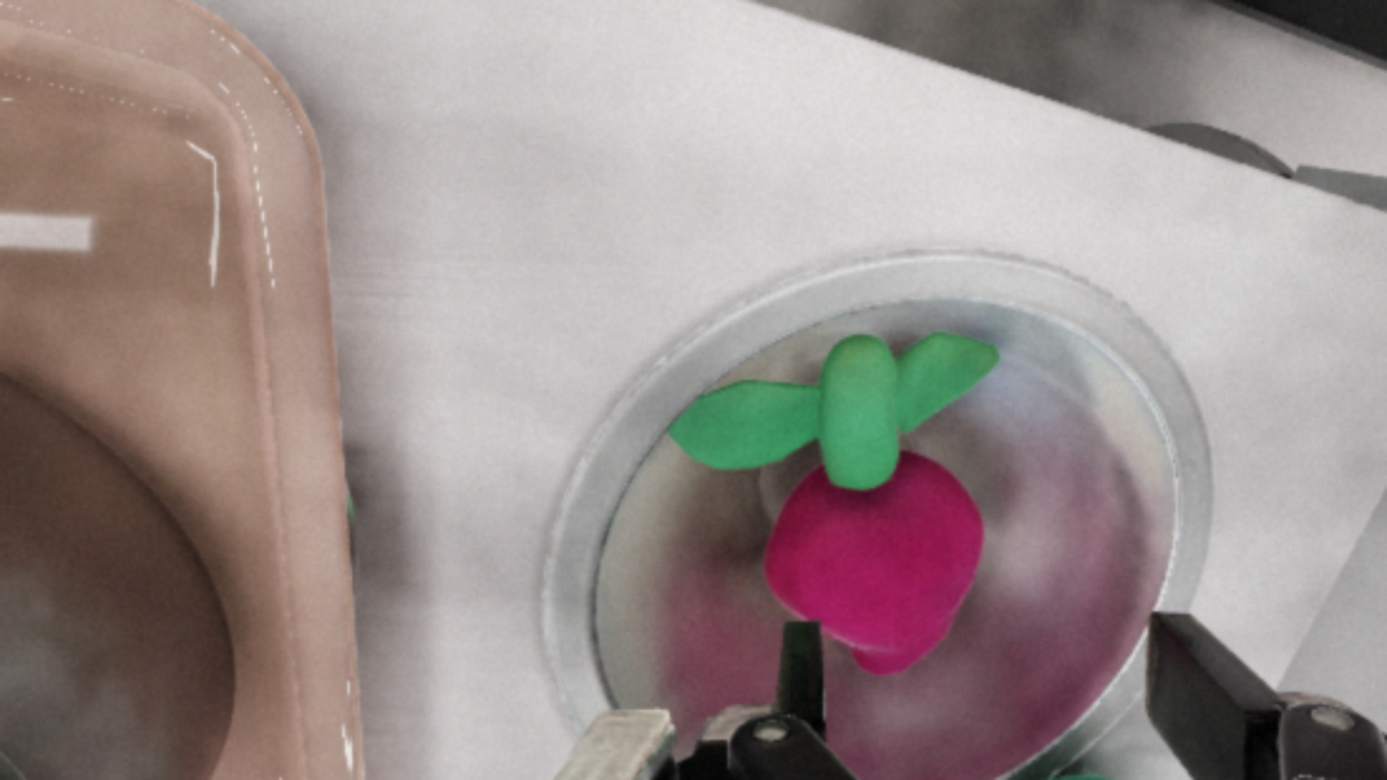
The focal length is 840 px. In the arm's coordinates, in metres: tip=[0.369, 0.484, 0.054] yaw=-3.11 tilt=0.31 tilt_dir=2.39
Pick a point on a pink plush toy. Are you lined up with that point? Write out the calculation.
Pink plush toy: at (879, 539)
Going straight down, the gripper lands at: (891, 516)
Error right in the image ≈ -0.004 m
Error up in the image ≈ -0.005 m
Image right, in the arm's axes = (cos(yaw), sin(yaw)) = (cos(-3.11), sin(-3.11)) = (-1.000, -0.032)
Image up, in the arm's axes = (-sin(yaw), cos(yaw)) = (0.032, -1.000)
Move = error right × image right + error up × image up = -0.004 × (-1.000, -0.032) + (-0.005) × (0.032, -1.000) = (0.004, 0.005) m
New position = tip + move = (0.369, 0.484) + (0.004, 0.005) = (0.373, 0.489) m
Distance to move = √(0.004² + 0.005²) = 0.006 m
Lined up (within 0.02 m)? 0.006 < 0.02, so yes
